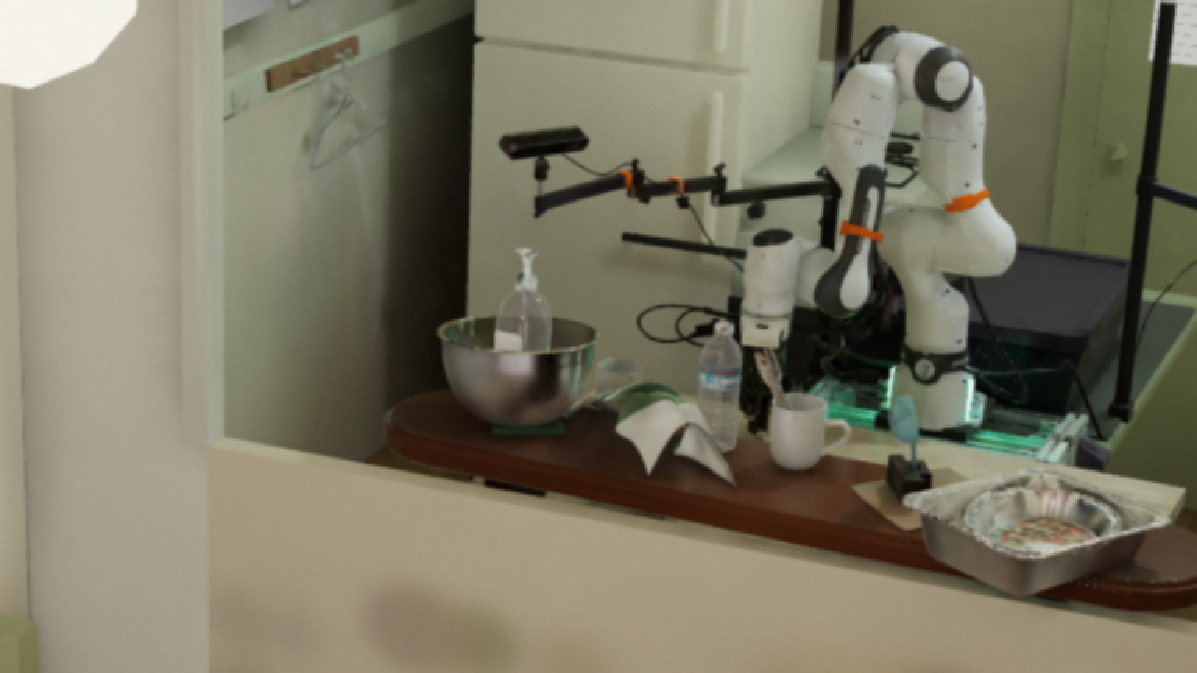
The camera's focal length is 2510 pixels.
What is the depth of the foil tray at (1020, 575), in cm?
369.8
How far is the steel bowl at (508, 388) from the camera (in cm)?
388.5
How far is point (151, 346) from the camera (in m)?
3.922
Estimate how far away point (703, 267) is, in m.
6.131
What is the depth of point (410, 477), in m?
3.852
